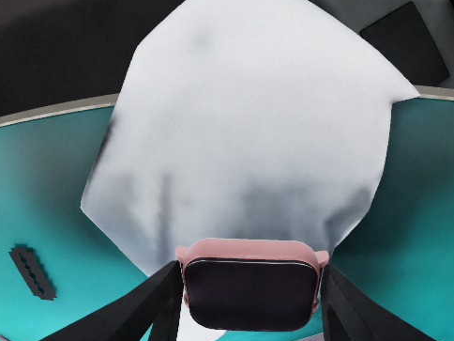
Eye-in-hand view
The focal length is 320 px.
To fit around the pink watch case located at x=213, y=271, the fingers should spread 5 centimetres.
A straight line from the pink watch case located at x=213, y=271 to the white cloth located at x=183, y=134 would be 5 centimetres long.
